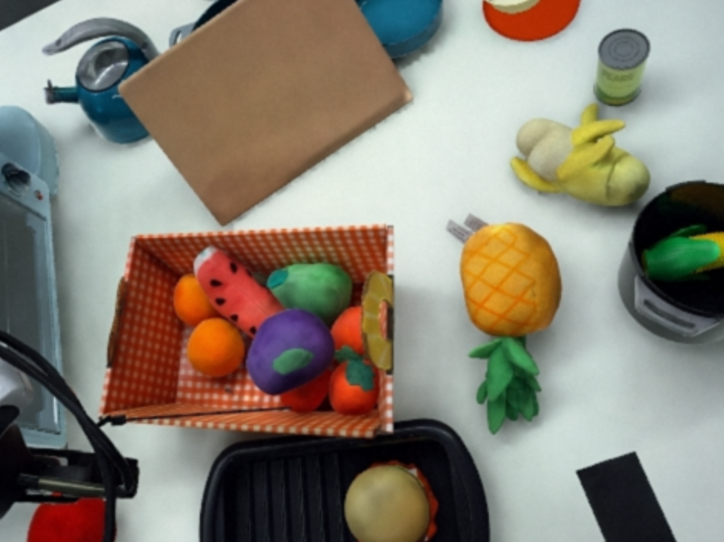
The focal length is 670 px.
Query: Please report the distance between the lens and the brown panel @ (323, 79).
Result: 702 mm
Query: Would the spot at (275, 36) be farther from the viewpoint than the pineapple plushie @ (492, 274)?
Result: yes
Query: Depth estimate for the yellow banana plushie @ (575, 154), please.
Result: 612 mm
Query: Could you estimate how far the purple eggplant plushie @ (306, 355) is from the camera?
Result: 558 mm
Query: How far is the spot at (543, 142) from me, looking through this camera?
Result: 625 mm
